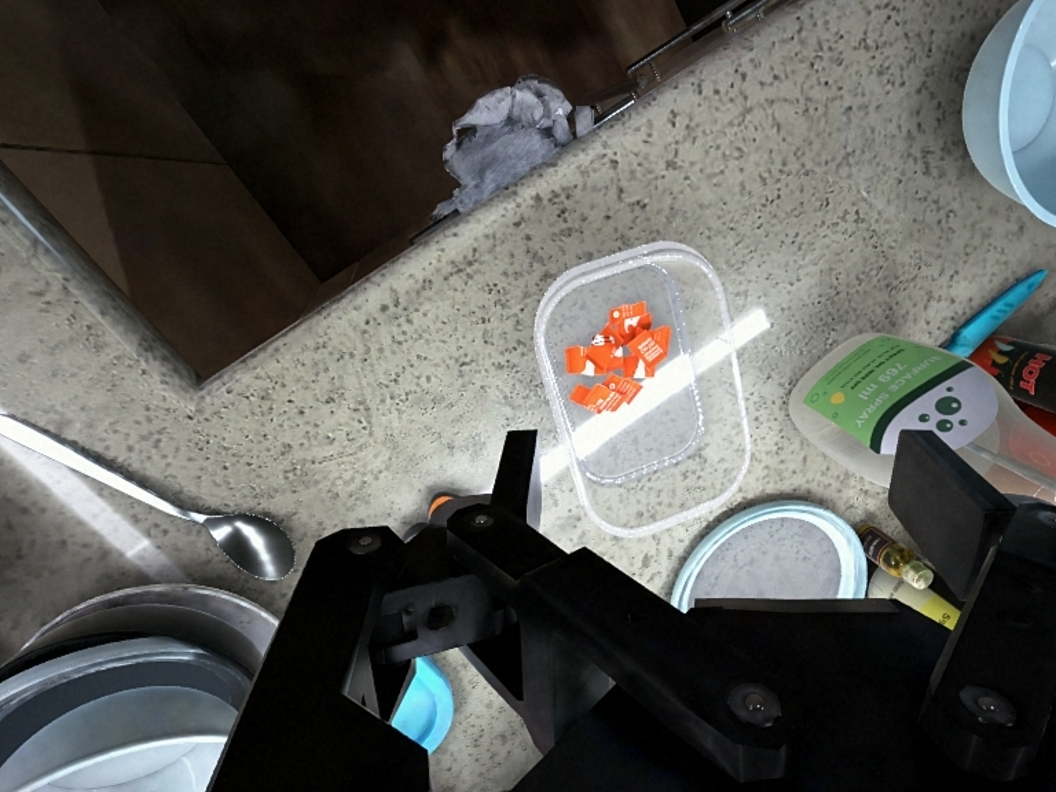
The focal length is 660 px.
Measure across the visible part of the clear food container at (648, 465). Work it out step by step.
Physical span ≈ 13.0 cm
Edge pixels: (553, 416), (738, 363)
Span in the image = √((738 - 553)² + (416 - 363)²) = 192 px
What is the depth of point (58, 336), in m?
0.382
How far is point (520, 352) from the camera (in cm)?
46.1
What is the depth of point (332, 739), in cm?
7.3
